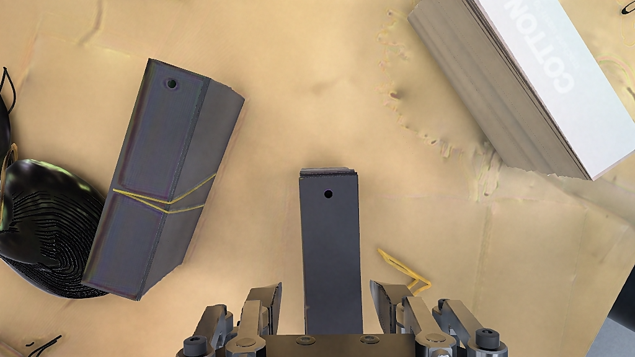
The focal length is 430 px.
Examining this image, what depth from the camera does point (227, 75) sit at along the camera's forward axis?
30.1cm

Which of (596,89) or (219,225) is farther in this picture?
(219,225)

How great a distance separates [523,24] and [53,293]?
0.32 m

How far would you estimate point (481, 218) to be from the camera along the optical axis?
1.015 feet

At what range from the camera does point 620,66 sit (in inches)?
11.98

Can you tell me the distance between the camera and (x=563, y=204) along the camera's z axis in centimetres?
30.9

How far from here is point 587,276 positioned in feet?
1.03

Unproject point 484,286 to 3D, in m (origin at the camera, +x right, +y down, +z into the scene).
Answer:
(0.122, 0.079, 0.312)

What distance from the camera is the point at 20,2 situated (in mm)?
297

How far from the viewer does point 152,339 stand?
1.021ft

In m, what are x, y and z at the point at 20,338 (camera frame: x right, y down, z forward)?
(-0.215, 0.116, 0.310)

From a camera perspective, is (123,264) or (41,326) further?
(41,326)

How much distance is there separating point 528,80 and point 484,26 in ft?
0.11

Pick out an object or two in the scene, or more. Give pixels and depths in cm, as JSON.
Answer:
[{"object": "twisted rubber band", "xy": [409, 273], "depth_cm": 30.7}, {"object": "white paper tag", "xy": [546, 25], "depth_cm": 19.4}, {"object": "dark tag", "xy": [323, 245], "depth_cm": 23.0}]

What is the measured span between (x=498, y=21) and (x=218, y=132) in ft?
0.56

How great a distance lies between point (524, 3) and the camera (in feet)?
0.63

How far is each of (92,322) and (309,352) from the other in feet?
0.83

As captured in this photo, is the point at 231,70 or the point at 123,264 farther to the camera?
the point at 231,70
